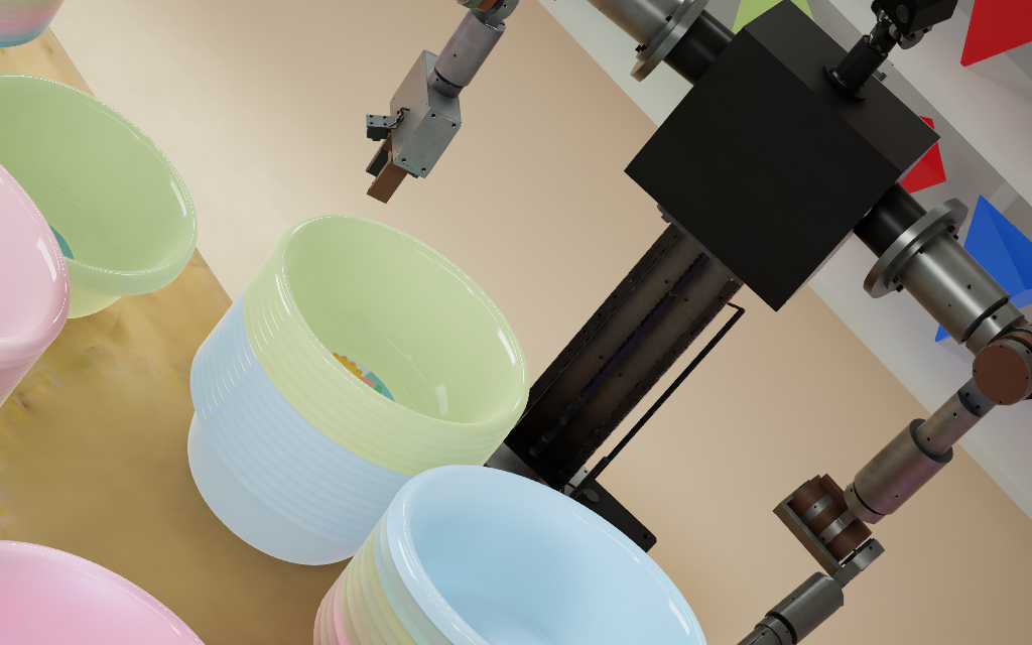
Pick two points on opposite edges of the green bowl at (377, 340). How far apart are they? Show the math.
True size: about 34.5 cm
Opposite edges: (279, 237), (519, 417)
Apparent size = sqrt((519 - 279)^2 + (417 - 237)^2) = 300 px
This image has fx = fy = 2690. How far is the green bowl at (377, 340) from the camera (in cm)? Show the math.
Distance from the camera = focal length * true size / apparent size = 2690 * 34.5 / 300 = 309.4 cm
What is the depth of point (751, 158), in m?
3.589
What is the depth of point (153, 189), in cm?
336.1
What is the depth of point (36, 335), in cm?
271.8
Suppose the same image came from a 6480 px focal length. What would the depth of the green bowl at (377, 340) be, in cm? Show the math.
Distance from the camera = focal length * true size / apparent size = 6480 * 34.5 / 300 = 745.2 cm
